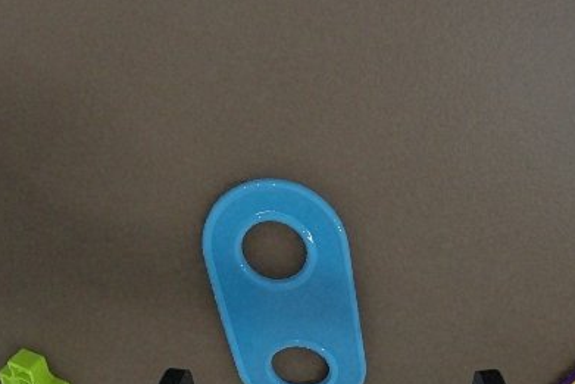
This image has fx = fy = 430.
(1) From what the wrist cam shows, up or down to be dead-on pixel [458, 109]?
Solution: up
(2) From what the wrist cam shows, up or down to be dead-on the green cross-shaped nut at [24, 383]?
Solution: down
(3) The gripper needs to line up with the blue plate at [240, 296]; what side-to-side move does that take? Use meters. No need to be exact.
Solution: left: 0.03
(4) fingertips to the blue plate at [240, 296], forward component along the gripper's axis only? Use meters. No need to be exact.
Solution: 0.04
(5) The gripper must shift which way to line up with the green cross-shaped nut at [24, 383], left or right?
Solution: left
